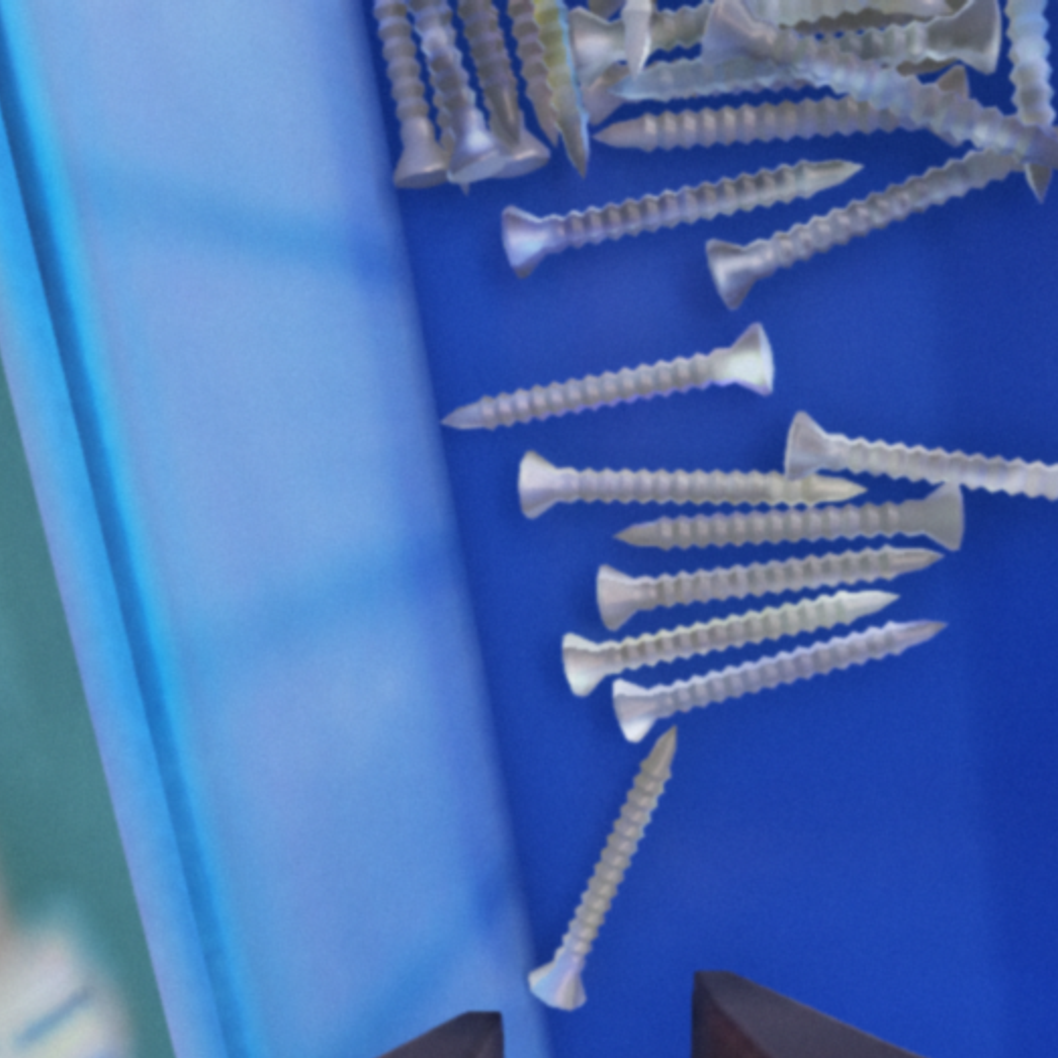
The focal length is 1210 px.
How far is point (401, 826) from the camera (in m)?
0.10
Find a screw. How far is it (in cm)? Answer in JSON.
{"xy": [832, 229], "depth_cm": 9.7}
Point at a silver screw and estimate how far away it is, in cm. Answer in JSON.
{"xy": [555, 992], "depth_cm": 11.5}
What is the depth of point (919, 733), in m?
0.11
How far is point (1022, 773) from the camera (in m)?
0.11
